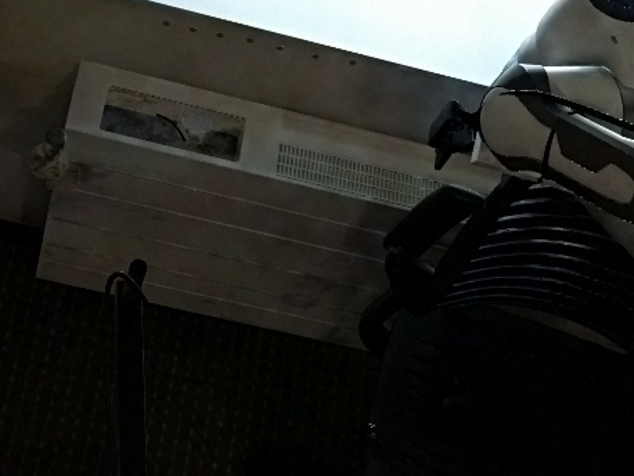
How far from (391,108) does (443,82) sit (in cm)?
9.6

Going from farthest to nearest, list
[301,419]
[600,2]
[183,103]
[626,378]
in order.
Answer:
[301,419]
[626,378]
[183,103]
[600,2]

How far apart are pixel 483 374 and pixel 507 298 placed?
11.6cm

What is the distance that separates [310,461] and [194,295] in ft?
1.064

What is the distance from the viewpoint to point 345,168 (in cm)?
190.4

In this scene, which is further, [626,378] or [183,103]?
[626,378]

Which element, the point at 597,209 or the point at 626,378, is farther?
the point at 626,378

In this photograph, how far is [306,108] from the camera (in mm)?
1921

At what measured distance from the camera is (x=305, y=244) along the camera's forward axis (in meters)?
2.002

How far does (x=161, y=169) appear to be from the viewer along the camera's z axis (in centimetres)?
187.3

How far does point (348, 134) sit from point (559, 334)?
1.468 feet

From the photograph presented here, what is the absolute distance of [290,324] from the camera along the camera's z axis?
223.2cm

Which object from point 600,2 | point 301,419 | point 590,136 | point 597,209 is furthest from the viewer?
point 301,419

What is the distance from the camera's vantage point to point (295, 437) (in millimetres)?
2293

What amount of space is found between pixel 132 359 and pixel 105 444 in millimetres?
1281

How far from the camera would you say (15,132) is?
204.2cm

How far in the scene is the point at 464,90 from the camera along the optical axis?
1.851 metres

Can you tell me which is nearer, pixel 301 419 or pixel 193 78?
pixel 193 78

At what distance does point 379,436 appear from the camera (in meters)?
1.858

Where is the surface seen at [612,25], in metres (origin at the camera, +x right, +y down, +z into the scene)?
(0.277, -0.199, 1.289)

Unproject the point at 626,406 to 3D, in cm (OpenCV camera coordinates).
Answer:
(45.1, 24.6, 199.8)

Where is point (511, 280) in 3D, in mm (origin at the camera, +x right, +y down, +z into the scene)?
(260, 56, 1827)

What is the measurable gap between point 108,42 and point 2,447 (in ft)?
2.325
